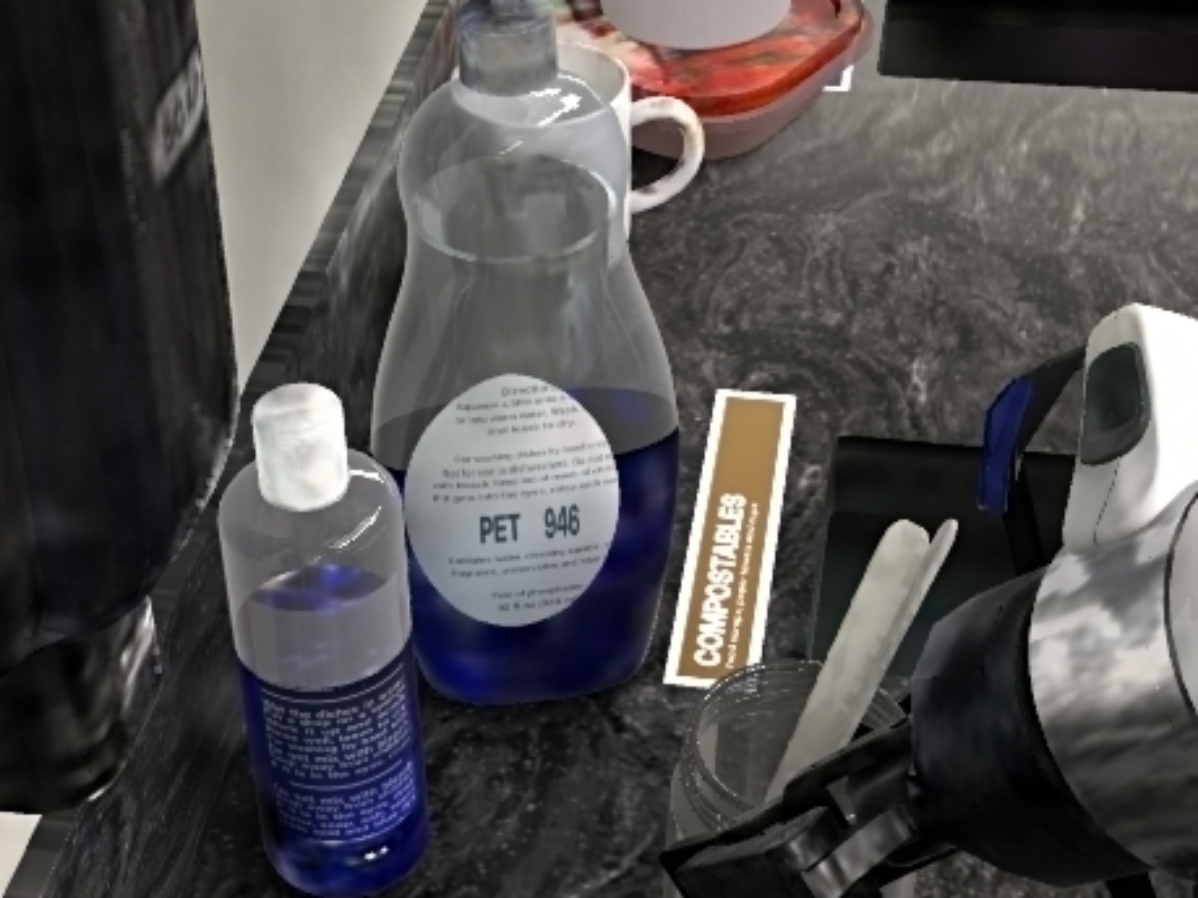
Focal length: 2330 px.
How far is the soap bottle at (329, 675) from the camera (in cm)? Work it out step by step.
Physical span: about 5.5 cm
Edges: (240, 685), (414, 666)
Apparent span = sqrt((414 - 240)^2 + (685 - 666)^2) = 175 px
Depth = focal length * physical span / apparent span = 2330 * 5.5 / 175 = 73.2 cm
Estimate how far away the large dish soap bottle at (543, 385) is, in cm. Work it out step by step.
Physical span: about 9.9 cm
Edges: (373, 402), (670, 373)
Apparent span = sqrt((670 - 373)^2 + (402 - 373)^2) = 298 px
Depth = focal length * physical span / apparent span = 2330 * 9.9 / 298 = 77.4 cm
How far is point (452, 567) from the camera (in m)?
0.80
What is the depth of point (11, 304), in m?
0.36
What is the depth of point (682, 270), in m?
1.06
